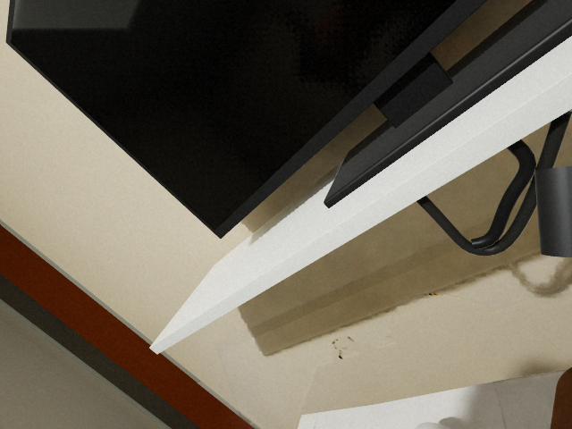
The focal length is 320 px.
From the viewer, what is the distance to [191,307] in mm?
571

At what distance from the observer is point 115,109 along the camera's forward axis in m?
0.466

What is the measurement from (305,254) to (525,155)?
200 millimetres

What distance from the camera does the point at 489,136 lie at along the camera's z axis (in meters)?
0.212

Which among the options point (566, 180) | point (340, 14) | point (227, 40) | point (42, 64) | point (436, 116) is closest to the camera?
point (566, 180)

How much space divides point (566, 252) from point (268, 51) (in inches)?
13.39

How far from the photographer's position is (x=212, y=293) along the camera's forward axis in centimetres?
51.6

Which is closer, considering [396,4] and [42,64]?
[396,4]

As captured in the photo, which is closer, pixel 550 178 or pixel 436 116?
pixel 550 178

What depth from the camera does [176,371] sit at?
63.71 inches

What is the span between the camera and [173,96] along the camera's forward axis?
420mm

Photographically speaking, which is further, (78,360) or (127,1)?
(78,360)

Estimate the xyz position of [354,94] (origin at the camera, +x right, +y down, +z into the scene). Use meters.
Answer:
(0.074, -0.130, 0.341)

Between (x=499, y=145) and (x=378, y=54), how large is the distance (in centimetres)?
15.9

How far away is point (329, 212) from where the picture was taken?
1.140 ft

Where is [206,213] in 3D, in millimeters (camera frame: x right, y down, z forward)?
(-131, -2, 518)

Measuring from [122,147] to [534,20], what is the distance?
53.0cm

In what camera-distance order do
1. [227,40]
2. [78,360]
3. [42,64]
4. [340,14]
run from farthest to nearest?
1. [78,360]
2. [42,64]
3. [227,40]
4. [340,14]

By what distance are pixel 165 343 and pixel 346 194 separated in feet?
1.411

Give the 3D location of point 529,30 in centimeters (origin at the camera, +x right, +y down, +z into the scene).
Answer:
(19.9, -15.0, 25.7)

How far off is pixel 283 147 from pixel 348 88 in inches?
4.20

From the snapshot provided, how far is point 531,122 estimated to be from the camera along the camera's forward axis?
0.200 metres

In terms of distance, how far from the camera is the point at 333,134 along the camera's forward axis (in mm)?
373
